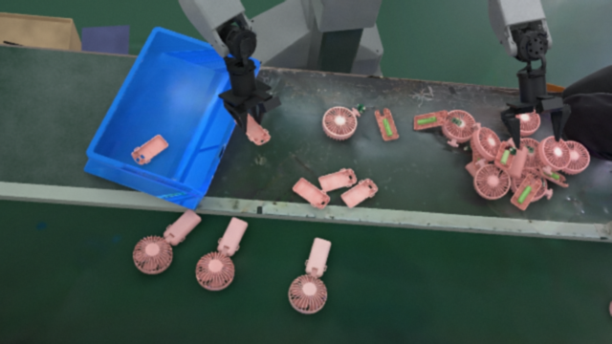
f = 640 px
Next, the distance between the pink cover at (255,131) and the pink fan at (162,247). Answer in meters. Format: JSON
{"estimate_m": 0.35}
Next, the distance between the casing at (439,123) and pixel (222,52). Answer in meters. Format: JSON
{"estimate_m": 0.64}
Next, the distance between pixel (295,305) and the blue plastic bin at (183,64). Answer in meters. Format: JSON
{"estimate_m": 0.72}
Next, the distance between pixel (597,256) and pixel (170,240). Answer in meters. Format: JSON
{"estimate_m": 1.07}
